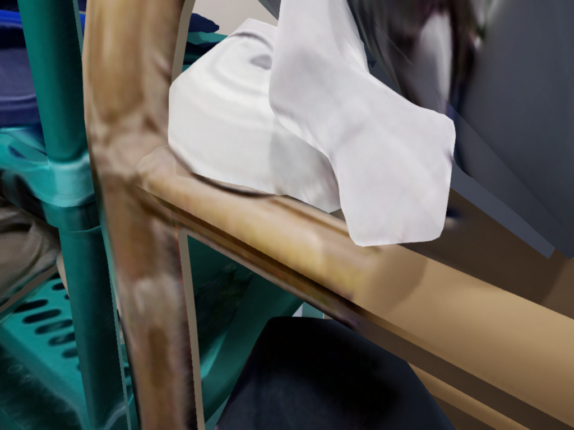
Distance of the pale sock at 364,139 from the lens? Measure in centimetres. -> about 9.2 cm
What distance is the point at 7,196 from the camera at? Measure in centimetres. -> about 24.8 cm
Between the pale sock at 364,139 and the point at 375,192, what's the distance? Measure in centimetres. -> about 1.1 cm
